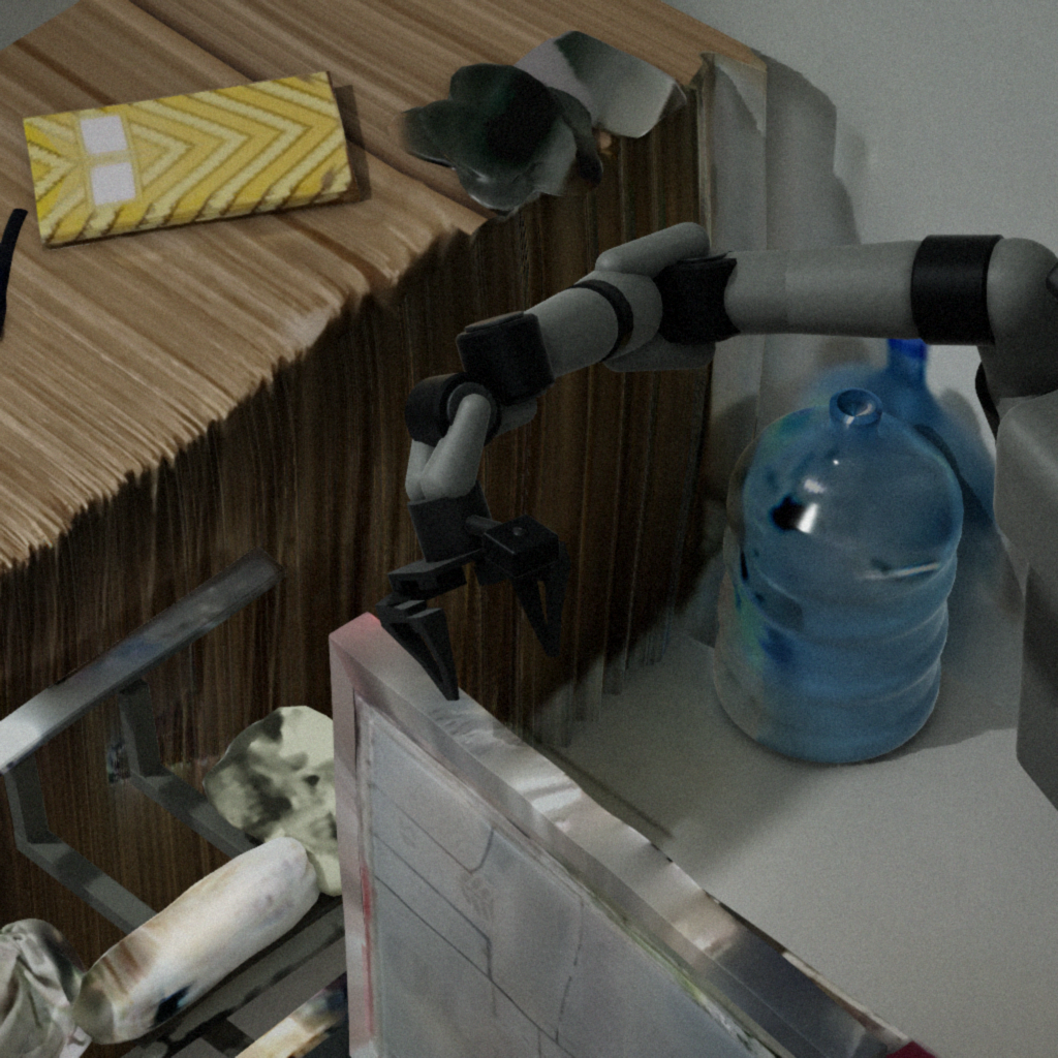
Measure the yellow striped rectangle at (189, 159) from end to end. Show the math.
Physical size ≈ 33.2 cm
Edges: (33, 184), (344, 135)
Apparent size = √((344 - 33)² + (184 - 135)²) = 315 px
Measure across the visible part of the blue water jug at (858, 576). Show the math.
Physical size ≈ 26.6 cm
Edges: (724, 563), (952, 586)
Apparent size = √((952 - 724)² + (586 - 563)²) = 229 px
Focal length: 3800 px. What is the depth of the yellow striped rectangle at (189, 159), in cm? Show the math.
Distance from the camera = focal length × physical size / apparent size = 3800 × 33.2 / 315 = 400.5 cm
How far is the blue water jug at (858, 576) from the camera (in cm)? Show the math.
Distance from the camera = focal length × physical size / apparent size = 3800 × 26.6 / 229 = 441.4 cm
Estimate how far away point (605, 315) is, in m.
2.94
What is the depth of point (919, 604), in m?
4.36
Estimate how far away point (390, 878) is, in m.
3.00
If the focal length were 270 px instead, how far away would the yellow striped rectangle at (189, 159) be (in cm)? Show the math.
Distance from the camera = focal length × physical size / apparent size = 270 × 33.2 / 315 = 28.5 cm
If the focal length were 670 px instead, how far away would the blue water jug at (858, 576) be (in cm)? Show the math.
Distance from the camera = focal length × physical size / apparent size = 670 × 26.6 / 229 = 77.8 cm
